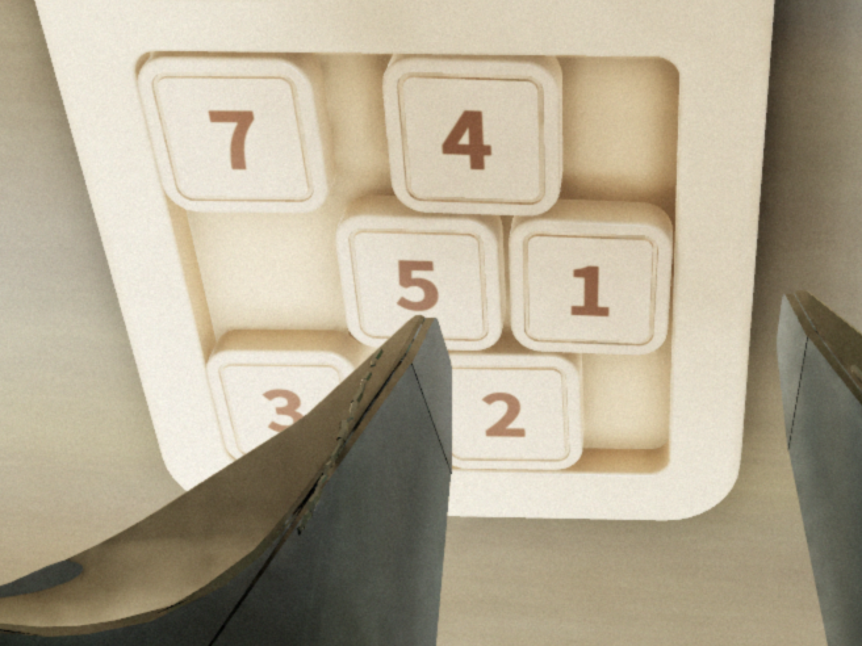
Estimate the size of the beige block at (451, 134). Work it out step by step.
True size: about 2.8 cm
Opposite edges: (386, 134), (562, 134)
Size in pixels = 562 - 386 = 176 px
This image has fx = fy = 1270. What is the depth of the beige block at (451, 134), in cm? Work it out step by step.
Distance = focal length * true size / size in pixels = 1270 * 2.8 / 176 = 20.2 cm
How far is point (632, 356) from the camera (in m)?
0.239
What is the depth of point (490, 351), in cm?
23.0
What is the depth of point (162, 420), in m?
0.242
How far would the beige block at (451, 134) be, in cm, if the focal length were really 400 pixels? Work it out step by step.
Distance = focal length * true size / size in pixels = 400 * 2.8 / 176 = 6.4 cm
